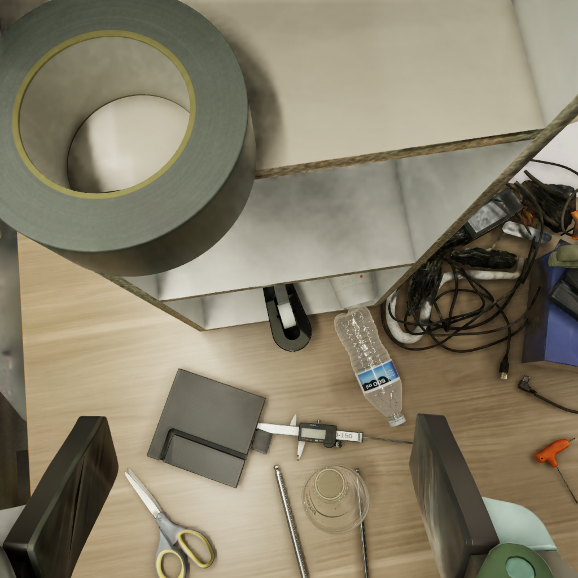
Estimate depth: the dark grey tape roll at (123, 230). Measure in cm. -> 21.1
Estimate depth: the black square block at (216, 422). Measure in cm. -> 81.7
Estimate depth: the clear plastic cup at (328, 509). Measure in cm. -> 78.1
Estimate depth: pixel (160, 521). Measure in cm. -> 80.2
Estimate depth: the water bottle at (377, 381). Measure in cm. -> 78.8
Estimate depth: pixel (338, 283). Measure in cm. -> 80.7
